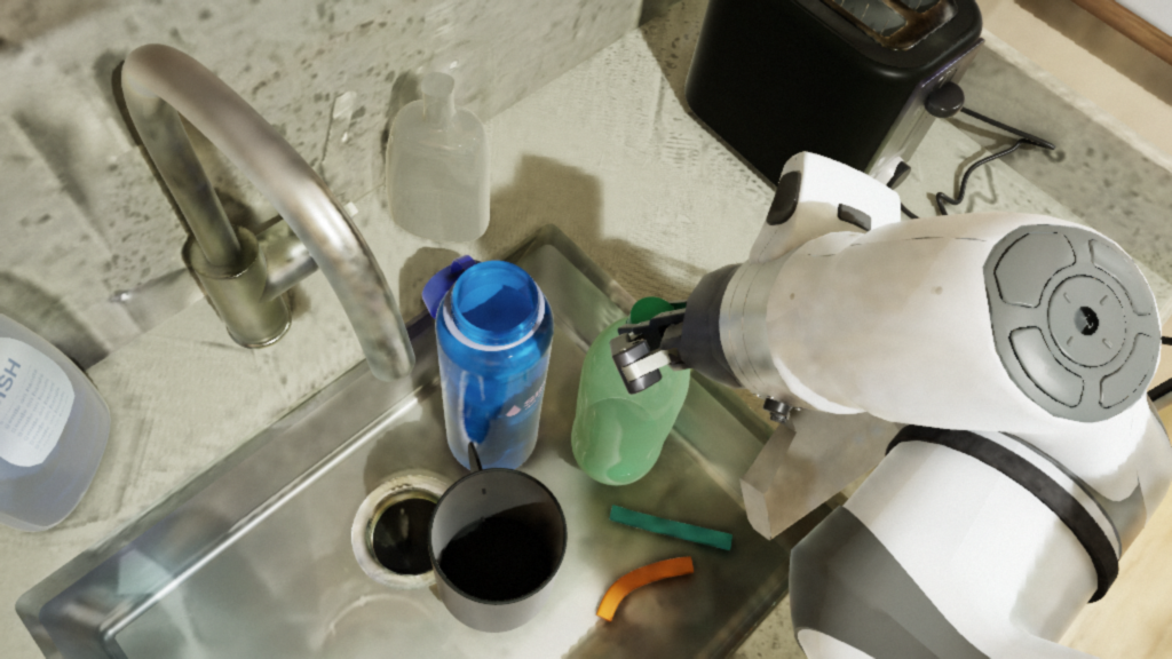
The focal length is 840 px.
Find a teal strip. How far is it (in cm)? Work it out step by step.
Pixel: (704, 534)
Edge pixels: (610, 512), (731, 542)
Apparent size = √((731 - 610)² + (542 - 512)²) = 125 px
Real size ≈ 12.2 cm
Depth = focal length · real size / apparent size = 840 · 12.2 / 125 = 82.0 cm
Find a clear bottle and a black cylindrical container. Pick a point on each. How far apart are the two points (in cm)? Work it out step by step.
Clear bottle: at (440, 145), depth ≈ 66.8 cm
Black cylindrical container: at (509, 534), depth ≈ 76.6 cm
Difference across the image ≈ 33.8 cm
Depth difference = 76.6 - 66.8 = 9.8 cm
Distance = √(difference across the image² + depth difference²) = √(33.8² + 9.8²) = 35.2 cm
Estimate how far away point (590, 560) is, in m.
0.808
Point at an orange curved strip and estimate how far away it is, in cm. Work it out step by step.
Pixel: (647, 576)
Edge pixels: (596, 611), (688, 556)
Apparent size = √((688 - 596)² + (611 - 556)²) = 107 px
Real size ≈ 10.4 cm
Depth = focal length · real size / apparent size = 840 · 10.4 / 107 = 81.6 cm
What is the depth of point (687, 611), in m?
0.794
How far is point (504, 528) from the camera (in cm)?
76.8
